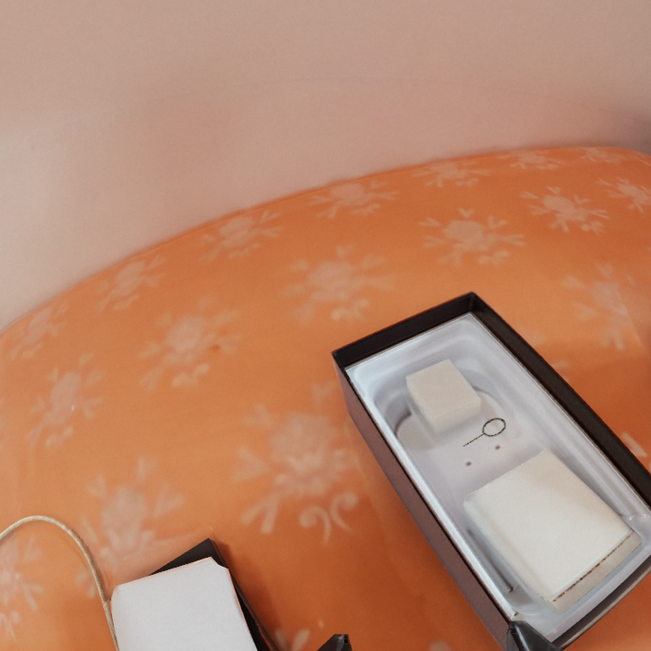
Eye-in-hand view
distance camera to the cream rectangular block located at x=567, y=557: 130 millimetres.
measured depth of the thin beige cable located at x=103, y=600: 191 millimetres.
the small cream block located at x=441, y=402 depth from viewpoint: 200 millimetres.
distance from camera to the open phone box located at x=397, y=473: 178 millimetres.
